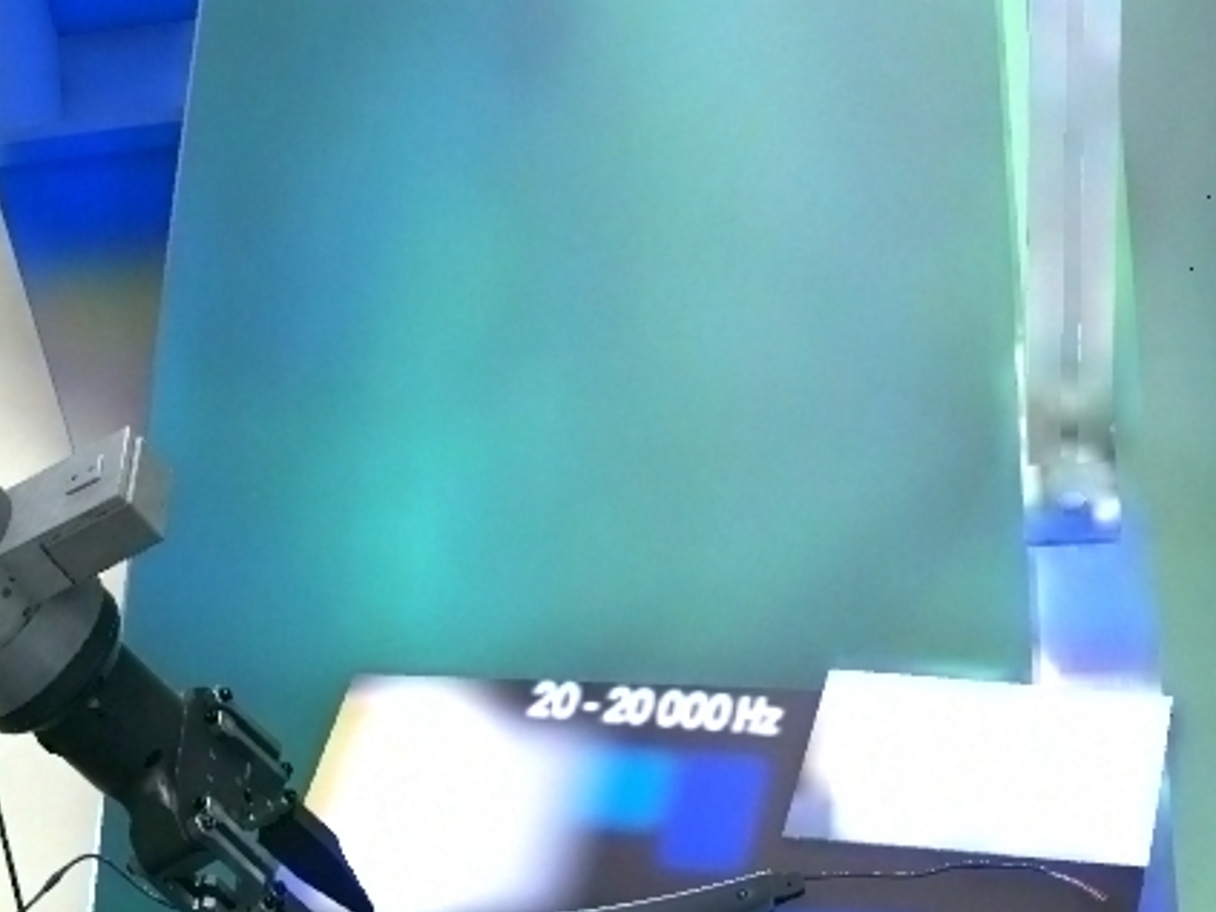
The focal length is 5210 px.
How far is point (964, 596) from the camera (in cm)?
236.5
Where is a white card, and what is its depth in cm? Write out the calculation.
Location: (898, 781)
Opposite edges: (805, 752), (1161, 781)
Size in the image = √((1161 − 805)² + (781 − 752)²) = 357 px
Physical size ≈ 15.6 cm
Distance from the camera = focal length × physical size ÷ size in the image = 5210 × 15.6 ÷ 357 = 227.7 cm
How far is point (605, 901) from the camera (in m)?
2.229
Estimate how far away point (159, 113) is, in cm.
348.8
